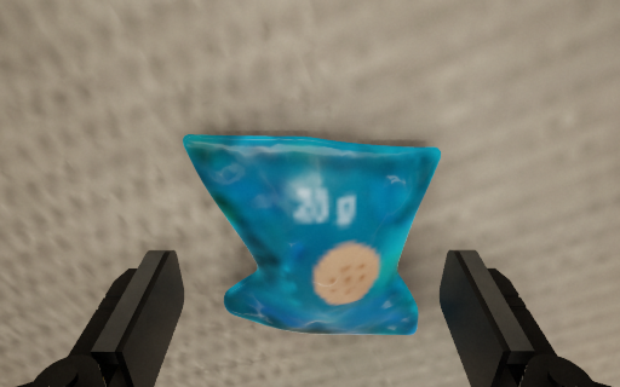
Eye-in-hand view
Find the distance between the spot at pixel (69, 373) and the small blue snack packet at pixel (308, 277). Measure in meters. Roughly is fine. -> about 0.06 m
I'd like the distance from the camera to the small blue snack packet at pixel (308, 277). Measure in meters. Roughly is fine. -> about 0.12 m
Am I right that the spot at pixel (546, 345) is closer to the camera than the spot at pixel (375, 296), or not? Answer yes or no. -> yes
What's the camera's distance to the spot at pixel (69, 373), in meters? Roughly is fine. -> about 0.08 m
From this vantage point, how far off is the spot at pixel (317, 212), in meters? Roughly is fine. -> about 0.11 m
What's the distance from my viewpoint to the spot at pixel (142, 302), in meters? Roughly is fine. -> about 0.10 m
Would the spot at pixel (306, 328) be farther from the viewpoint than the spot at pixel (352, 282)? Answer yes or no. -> yes
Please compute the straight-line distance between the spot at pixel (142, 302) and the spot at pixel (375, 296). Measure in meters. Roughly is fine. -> about 0.07 m
